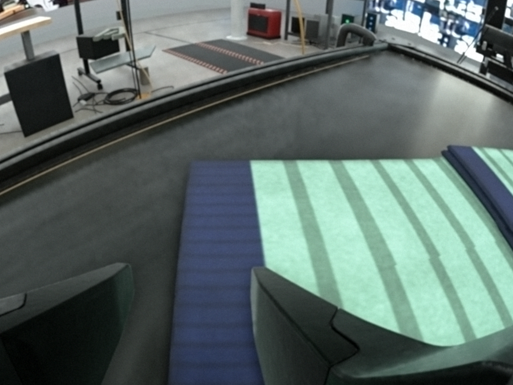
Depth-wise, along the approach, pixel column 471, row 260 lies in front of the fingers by 13 mm.
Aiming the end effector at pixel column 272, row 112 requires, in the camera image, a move up.
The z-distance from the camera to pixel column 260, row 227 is 118 mm.
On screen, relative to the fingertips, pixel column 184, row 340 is lower.
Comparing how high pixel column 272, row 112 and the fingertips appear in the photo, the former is higher.
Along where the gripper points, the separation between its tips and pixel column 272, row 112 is 151 mm.
